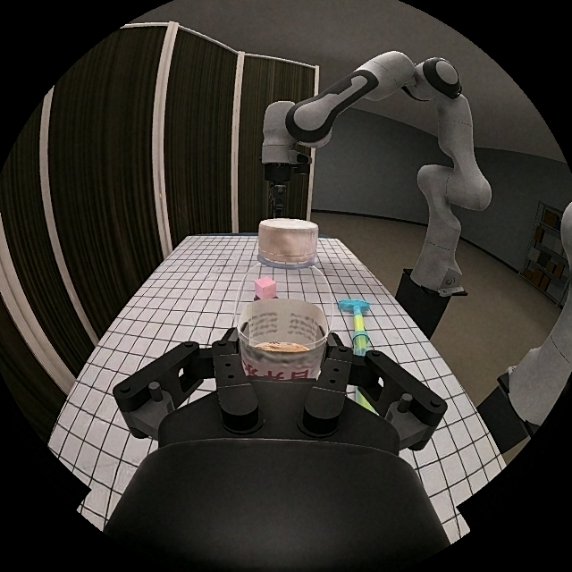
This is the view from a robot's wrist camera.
<question>Of the green tube toy at 360,343 and the spot at pixel 205,374, which lies nearer to the camera?</question>
<answer>the spot at pixel 205,374</answer>
<question>Of the spot at pixel 201,363 and the spot at pixel 112,141, which lies nearer to the camera?</question>
<answer>the spot at pixel 201,363</answer>
<question>Of the spot at pixel 148,143 and the spot at pixel 180,194, which lies nearer to the camera?</question>
<answer>the spot at pixel 148,143</answer>
<question>Of the spot at pixel 137,249 and the spot at pixel 318,135, which lies nearer to the camera?</question>
<answer>the spot at pixel 318,135</answer>
<question>The spot at pixel 201,363 from the green tube toy at 360,343, distance in centimetres?</question>
<answer>about 29.3 cm</answer>
